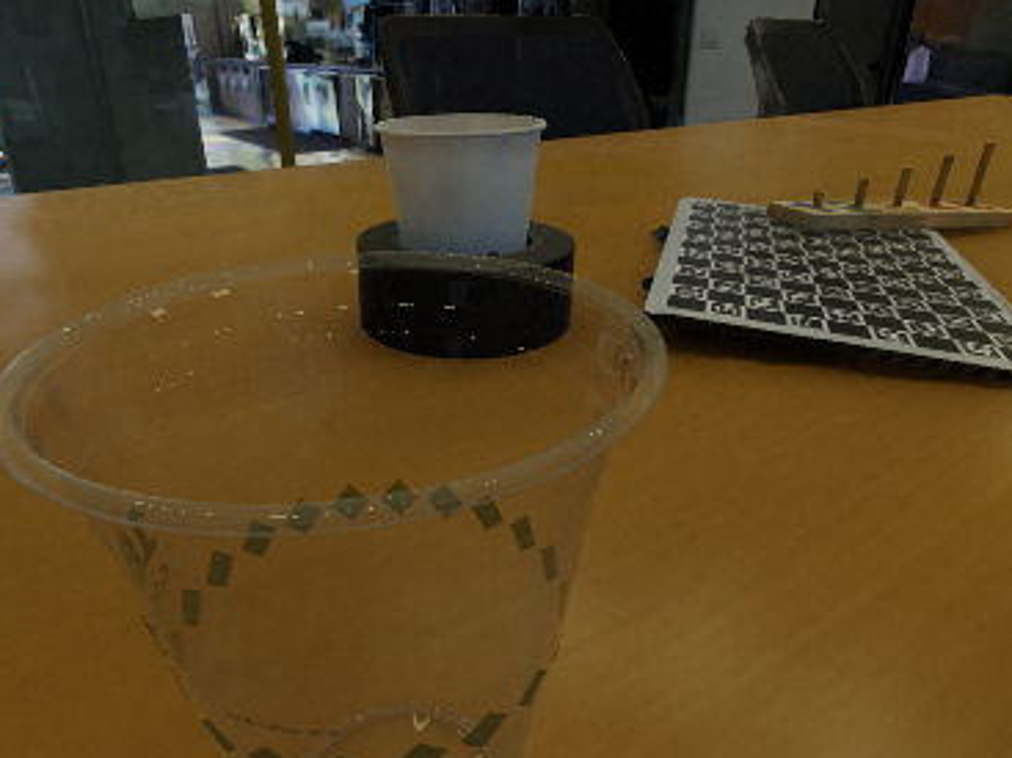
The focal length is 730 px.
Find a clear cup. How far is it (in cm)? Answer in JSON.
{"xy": [307, 599], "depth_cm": 8.4}
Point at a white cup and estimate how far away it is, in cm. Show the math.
Pixel: (464, 186)
Edge pixels: (389, 184), (534, 184)
Span in pixels = 534 − 389 = 145 px
Physical span ≈ 7.4 cm
Depth = focal length × physical span ÷ span in pixels = 730 × 7.4 ÷ 145 = 37.3 cm
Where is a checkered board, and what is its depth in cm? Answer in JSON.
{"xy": [798, 304], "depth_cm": 39.7}
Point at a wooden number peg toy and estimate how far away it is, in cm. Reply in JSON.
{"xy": [916, 219], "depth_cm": 57.2}
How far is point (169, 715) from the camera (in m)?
0.179
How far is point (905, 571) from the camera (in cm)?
22.5
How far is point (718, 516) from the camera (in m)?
0.251
